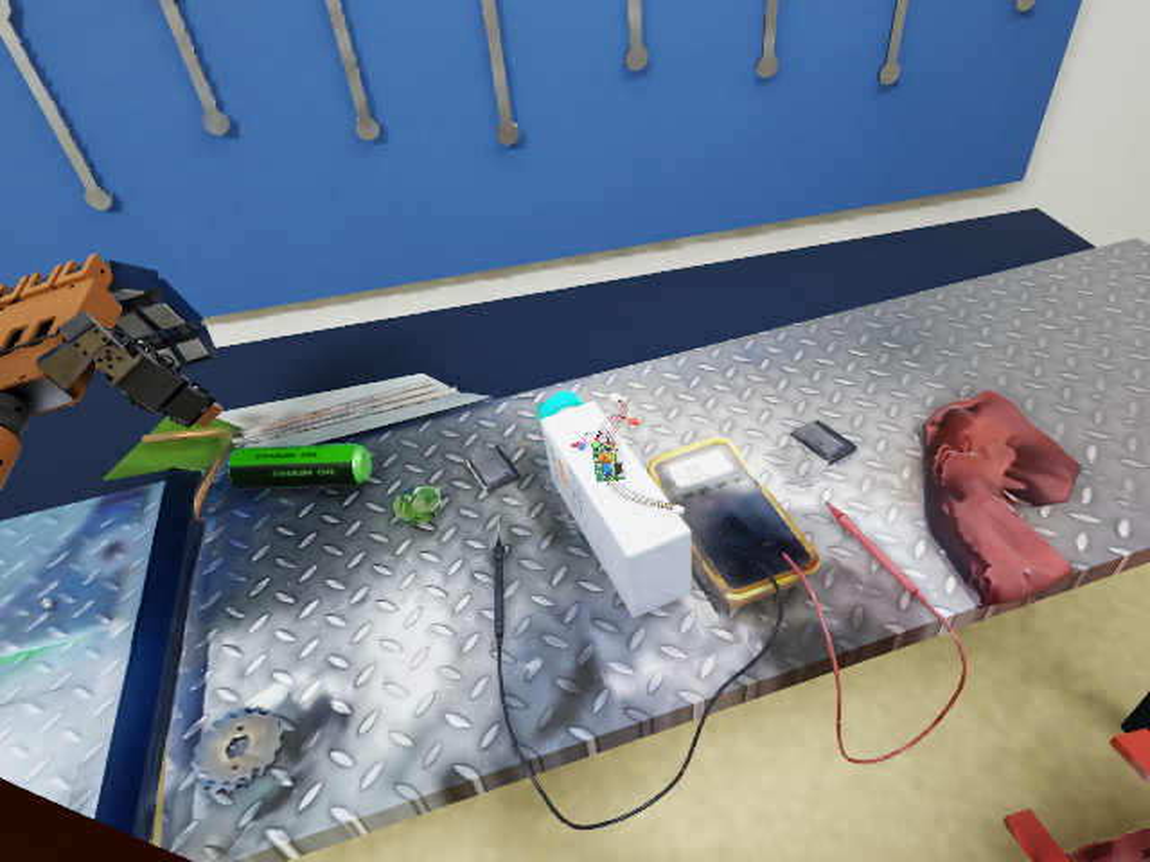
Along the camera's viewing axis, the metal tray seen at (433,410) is 92.2 cm out.
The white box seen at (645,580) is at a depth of 65.0 cm.
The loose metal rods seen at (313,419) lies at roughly 92.9 cm from the camera.
